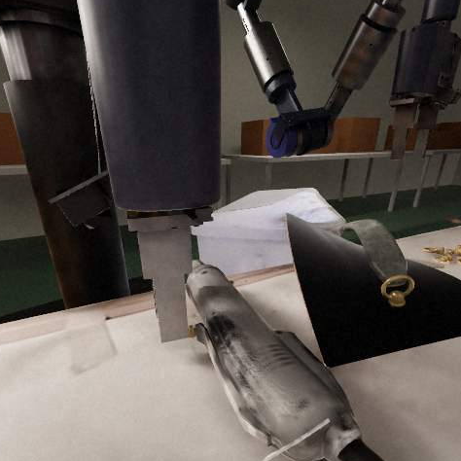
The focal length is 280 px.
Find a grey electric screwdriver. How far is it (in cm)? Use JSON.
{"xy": [311, 403], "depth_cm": 11.6}
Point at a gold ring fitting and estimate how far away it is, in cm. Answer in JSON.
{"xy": [397, 296], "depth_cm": 18.9}
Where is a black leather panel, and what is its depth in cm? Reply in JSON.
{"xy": [357, 315], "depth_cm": 20.0}
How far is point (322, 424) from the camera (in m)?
0.110
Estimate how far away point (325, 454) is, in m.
0.116
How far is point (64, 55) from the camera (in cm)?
49.0
